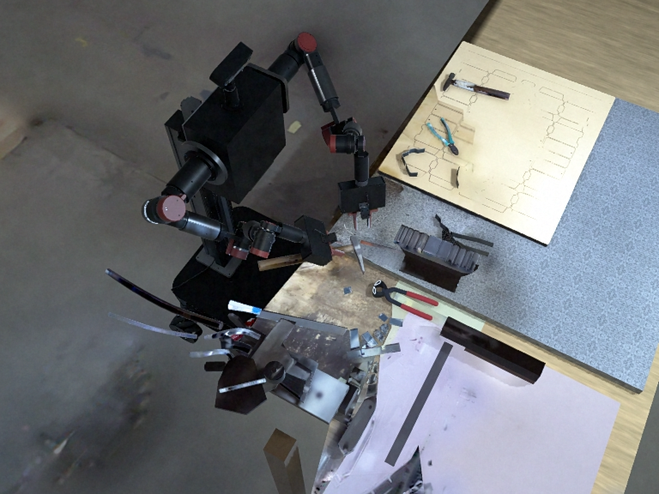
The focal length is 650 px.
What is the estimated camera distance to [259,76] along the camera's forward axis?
2022 millimetres

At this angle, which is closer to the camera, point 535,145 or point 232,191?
point 232,191

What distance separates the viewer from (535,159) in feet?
7.499

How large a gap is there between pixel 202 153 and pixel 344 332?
0.682m

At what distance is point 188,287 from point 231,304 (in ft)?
3.009

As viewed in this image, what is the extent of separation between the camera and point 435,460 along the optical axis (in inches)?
70.95

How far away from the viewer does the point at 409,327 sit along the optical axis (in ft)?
6.586

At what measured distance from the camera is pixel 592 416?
186.4 centimetres

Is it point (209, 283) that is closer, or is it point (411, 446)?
point (411, 446)

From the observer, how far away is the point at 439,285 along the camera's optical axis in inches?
80.49

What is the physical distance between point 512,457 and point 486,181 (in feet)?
3.012

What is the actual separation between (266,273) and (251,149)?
0.976 m

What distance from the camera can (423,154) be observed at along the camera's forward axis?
7.540 ft

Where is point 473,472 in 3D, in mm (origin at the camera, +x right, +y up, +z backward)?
(394, -619, -1784)

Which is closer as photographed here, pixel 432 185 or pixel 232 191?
pixel 232 191

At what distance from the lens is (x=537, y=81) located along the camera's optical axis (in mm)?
2479

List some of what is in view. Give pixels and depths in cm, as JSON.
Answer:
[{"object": "dark metal anvil", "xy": [424, 256], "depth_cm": 199.2}, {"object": "pale wooden board", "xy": [496, 157], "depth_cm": 229.2}, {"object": "long black block", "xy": [533, 368], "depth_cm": 185.1}, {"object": "pink sheet", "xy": [487, 451], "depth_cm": 181.4}, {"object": "metal machine", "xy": [251, 370], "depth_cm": 179.1}, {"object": "hammer", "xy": [299, 259], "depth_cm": 203.3}]

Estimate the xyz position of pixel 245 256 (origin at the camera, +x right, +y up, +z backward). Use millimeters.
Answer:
(-271, -29, -2111)
